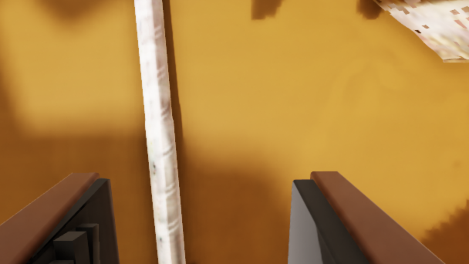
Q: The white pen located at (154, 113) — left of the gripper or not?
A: Yes.
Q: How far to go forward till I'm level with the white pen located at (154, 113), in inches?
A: 3.0 in along the approach axis.
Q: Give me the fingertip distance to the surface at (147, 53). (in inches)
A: I estimate 3.5 in.
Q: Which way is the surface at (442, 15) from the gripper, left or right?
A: Looks like right.
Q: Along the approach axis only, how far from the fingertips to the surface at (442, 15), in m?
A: I'd say 0.062 m.
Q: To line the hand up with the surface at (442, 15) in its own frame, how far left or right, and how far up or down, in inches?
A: It's 2.5 in right and 1.5 in up in the gripper's frame.
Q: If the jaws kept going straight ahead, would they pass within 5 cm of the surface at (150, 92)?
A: Yes.
